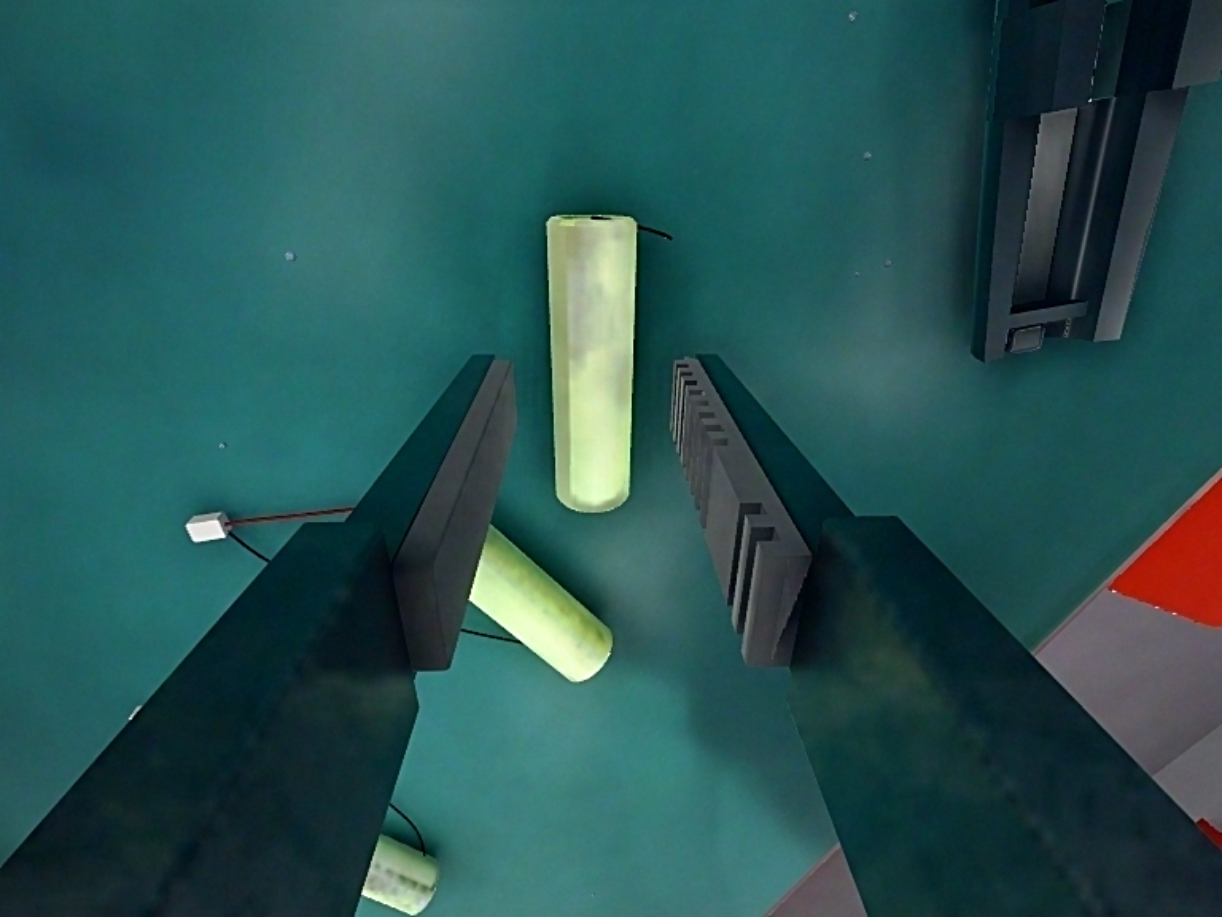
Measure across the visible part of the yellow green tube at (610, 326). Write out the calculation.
Physical span ≈ 5.1 cm
Opposite edges: (610, 215), (610, 509)
Apparent span = 509 − 215 = 294 px
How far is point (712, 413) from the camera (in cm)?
7.2
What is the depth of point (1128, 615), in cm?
115.8
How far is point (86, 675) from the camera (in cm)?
14.1
